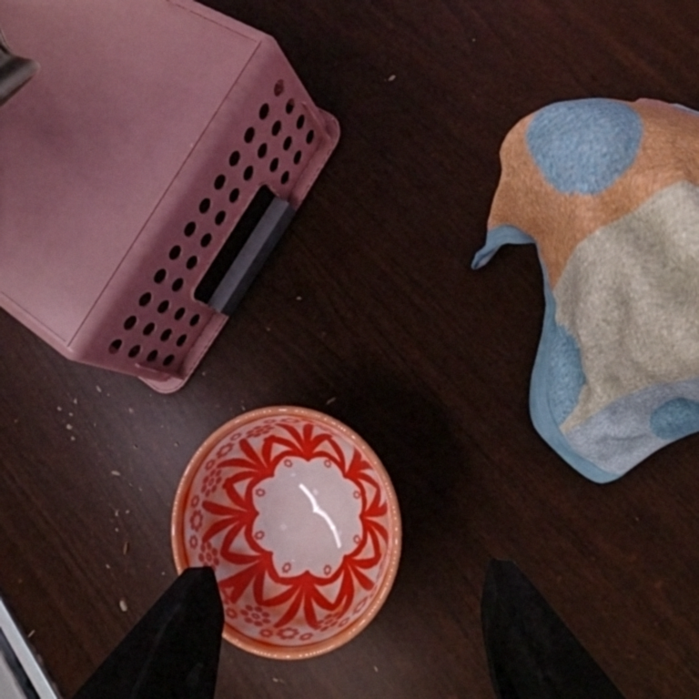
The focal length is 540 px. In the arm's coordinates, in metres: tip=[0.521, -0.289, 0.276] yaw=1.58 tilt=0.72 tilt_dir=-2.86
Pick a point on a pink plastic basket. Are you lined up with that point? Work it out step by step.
Pink plastic basket: at (157, 110)
Spot straight below the gripper: (438, 485)
Gap right in the image ≈ -0.131 m
Gap up in the image ≈ 0.192 m
Image right, in the arm's axes = (cos(yaw), sin(yaw)) = (cos(1.58), sin(1.58)) = (-0.009, 1.000)
Image up, in the arm's axes = (-sin(yaw), cos(yaw)) = (-1.000, -0.009)
Move = gap right × image right + gap up × image up = -0.131 × (-0.009, 1.000) + 0.192 × (-1.000, -0.009) = (-0.191, -0.133) m
New position = tip + move = (0.521, -0.289) + (-0.191, -0.133) = (0.330, -0.422) m
Length of the move = √((-0.191)² + (-0.133)²) = 0.233 m
Lined up (within 0.02 m)? 0.233 ≥ 0.02, so no
